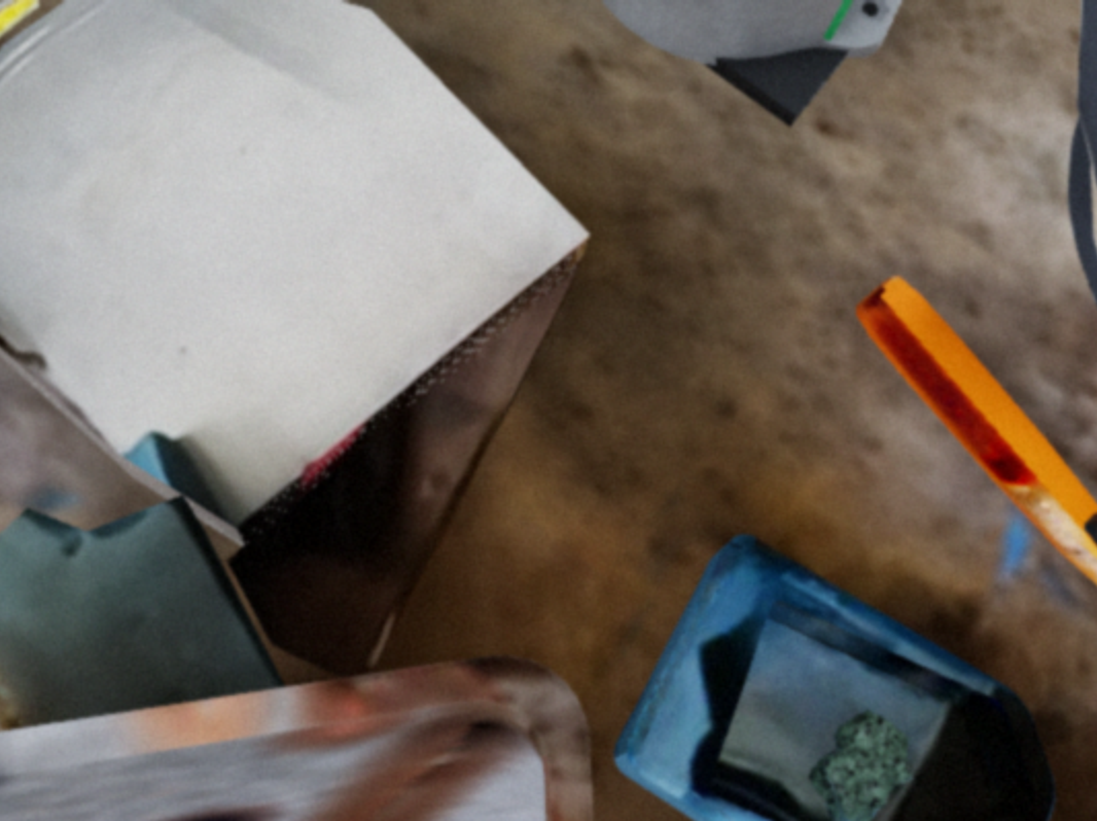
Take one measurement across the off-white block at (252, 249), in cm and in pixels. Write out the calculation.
True span: about 22.7 cm
Opposite edges: (32, 25), (397, 398)
Span in pixels = sqrt((397 - 32)^2 + (398 - 25)^2) = 522 px
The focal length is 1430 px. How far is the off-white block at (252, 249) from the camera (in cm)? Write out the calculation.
Distance from the camera = focal length * true span / span in pixels = 1430 * 22.7 / 522 = 62.2 cm
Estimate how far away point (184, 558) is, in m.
0.524
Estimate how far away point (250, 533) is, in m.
0.580
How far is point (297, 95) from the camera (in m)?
0.614
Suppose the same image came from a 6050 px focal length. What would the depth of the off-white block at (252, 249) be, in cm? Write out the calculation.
Distance from the camera = focal length * true span / span in pixels = 6050 * 22.7 / 522 = 263.1 cm
